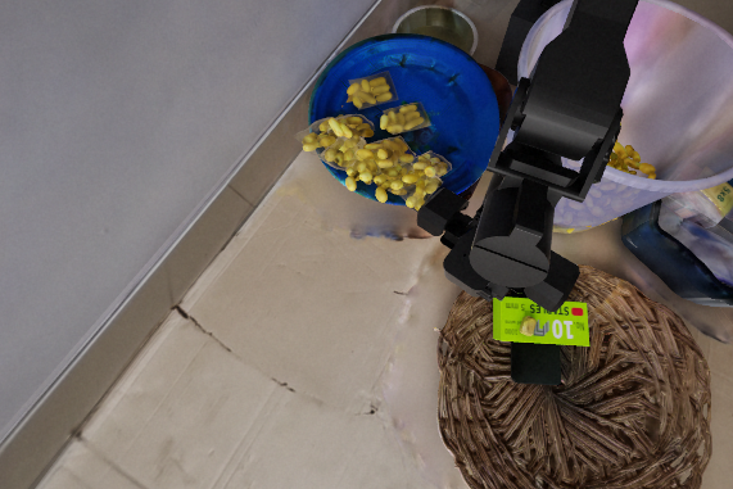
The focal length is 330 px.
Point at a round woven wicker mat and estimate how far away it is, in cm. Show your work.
Pixel: (601, 410)
Endpoints: (438, 403), (711, 397)
Apparent size = sqrt((711 - 438)^2 + (403 - 397)^2) = 273 px
Physical size ≈ 41.5 cm
Depth = focal length * physical size / apparent size = 330 * 41.5 / 273 = 50.2 cm
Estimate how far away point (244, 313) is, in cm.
56.8
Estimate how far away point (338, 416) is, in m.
0.518
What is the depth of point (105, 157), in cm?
37.1
